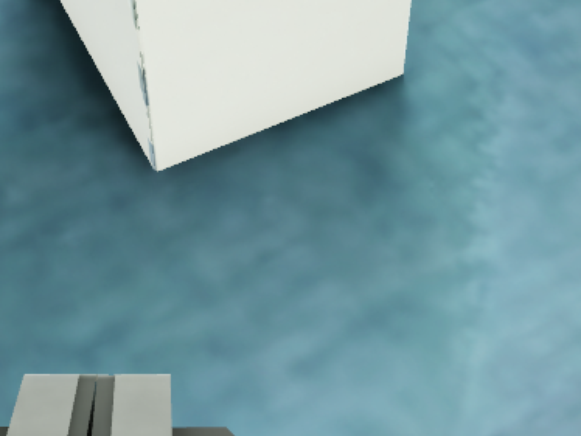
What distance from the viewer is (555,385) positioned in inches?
12.82

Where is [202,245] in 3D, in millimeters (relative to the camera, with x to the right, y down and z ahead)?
(-23, 7, 349)

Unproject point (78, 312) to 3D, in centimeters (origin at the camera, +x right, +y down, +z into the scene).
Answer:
(-5.4, 2.4, 33.5)

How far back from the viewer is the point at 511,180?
364mm

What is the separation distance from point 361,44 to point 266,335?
0.089m

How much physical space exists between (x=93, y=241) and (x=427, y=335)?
91mm

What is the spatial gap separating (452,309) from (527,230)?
0.108ft

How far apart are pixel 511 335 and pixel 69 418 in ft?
0.772

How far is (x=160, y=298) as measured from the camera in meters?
0.338

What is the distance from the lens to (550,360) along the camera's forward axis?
1.082ft

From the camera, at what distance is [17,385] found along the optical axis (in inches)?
12.67

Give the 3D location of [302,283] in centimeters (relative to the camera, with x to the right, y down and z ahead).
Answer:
(0.3, 1.7, 34.2)

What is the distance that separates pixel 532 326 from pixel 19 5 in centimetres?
18.3

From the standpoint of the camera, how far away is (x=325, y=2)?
0.348 meters

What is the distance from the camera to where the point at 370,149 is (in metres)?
0.369

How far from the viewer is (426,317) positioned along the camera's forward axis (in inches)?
13.25

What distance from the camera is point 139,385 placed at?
0.384ft
